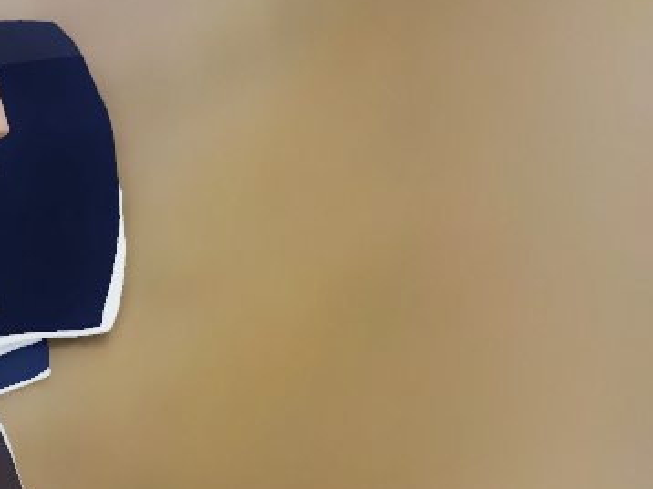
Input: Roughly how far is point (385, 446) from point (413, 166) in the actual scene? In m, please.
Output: approx. 0.23 metres
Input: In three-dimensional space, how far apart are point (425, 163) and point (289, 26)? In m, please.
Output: approx. 0.15 metres
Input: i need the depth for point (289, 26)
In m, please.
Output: approx. 2.81 metres
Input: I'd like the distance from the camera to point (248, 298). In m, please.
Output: approx. 2.65 metres
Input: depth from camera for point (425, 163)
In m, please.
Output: approx. 2.74 metres
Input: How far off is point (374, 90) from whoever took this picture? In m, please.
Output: approx. 2.78 metres
